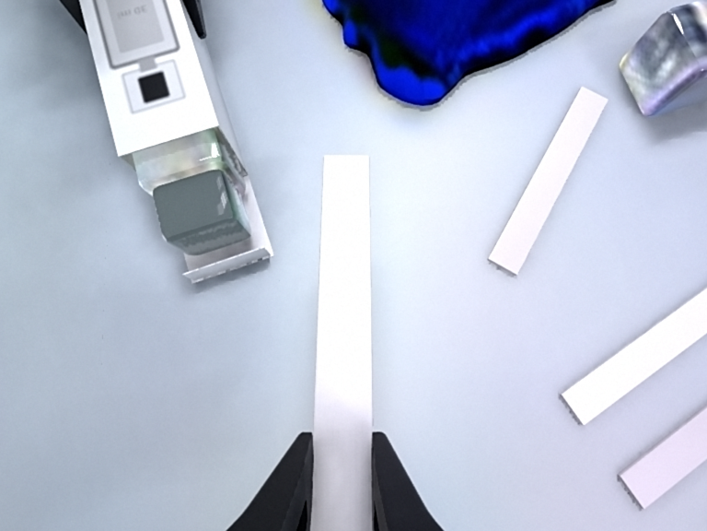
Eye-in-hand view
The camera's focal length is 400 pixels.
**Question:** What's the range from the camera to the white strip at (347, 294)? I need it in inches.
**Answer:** That's 4.7 inches.

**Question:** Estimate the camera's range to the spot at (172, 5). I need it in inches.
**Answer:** I'd estimate 7.0 inches.

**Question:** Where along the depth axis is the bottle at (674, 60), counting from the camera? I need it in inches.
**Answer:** Close to 7.4 inches.

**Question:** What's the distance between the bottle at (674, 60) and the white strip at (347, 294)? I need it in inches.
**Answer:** approx 7.8 inches

